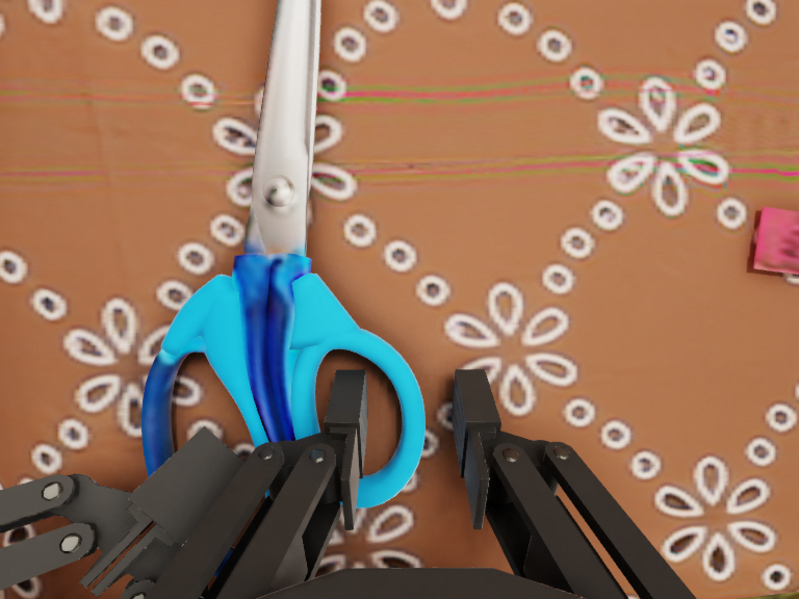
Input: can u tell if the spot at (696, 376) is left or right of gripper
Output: right
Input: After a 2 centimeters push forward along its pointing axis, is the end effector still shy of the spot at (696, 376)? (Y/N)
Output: N
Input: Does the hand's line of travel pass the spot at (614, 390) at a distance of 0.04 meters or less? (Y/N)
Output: N
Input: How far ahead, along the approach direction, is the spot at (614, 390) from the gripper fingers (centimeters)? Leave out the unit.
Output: 0.6
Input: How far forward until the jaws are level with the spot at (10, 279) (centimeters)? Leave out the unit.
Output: 1.2
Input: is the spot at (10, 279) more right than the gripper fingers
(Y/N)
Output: N
